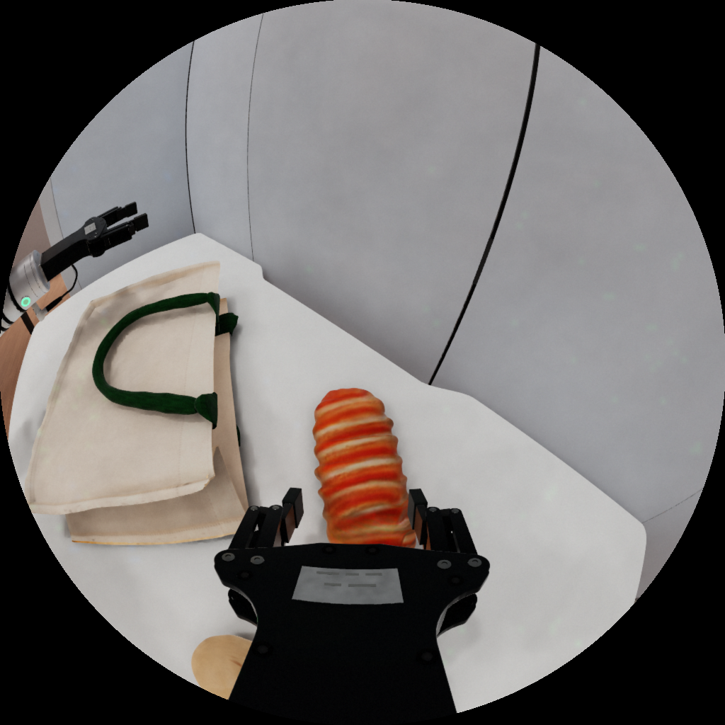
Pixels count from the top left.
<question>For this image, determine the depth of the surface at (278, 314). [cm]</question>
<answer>32.4 centimeters</answer>
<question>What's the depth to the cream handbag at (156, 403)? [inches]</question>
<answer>5.3 inches</answer>
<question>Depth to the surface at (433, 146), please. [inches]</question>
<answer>5.9 inches</answer>
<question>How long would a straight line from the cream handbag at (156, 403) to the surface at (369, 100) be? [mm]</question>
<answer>324 millimeters</answer>
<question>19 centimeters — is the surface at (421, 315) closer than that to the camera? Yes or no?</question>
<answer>No</answer>
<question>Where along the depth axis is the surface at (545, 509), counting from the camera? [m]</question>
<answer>0.171 meters</answer>
